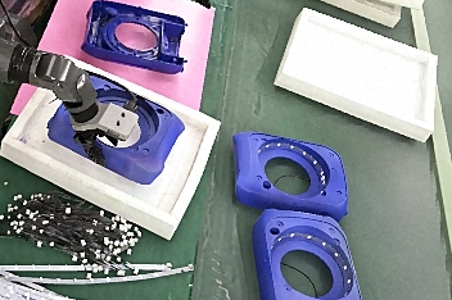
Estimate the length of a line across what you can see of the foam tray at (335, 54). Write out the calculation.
True size ≈ 35.0 cm
Opposite edges: (286, 46), (433, 100)
Size in the image = √((433 − 286)² + (100 − 46)²) = 157 px
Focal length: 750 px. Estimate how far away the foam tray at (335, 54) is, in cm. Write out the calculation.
Depth = focal length × true size / size in the image = 750 × 35.0 / 157 = 167.2 cm
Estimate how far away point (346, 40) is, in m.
1.862
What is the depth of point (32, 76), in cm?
121.7
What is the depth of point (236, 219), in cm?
141.6
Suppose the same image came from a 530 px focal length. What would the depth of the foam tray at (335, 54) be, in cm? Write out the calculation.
Depth = focal length × true size / size in the image = 530 × 35.0 / 157 = 118.2 cm
